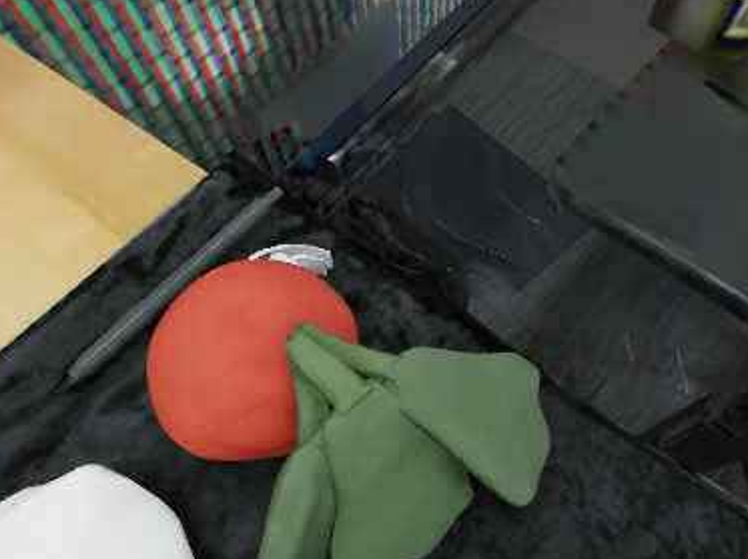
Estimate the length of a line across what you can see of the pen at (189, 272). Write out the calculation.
True size ≈ 14.2 cm
Edges: (54, 393), (282, 190)
Apparent size = √((282 - 54)² + (393 - 190)²) = 305 px
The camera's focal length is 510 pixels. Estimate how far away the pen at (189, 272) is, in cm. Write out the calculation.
Distance = focal length × true size / apparent size = 510 × 14.2 / 305 = 23.7 cm
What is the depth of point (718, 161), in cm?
36.1
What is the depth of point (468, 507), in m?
0.217
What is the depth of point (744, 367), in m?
0.364
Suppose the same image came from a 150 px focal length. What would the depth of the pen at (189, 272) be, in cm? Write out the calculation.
Distance = focal length × true size / apparent size = 150 × 14.2 / 305 = 7.0 cm
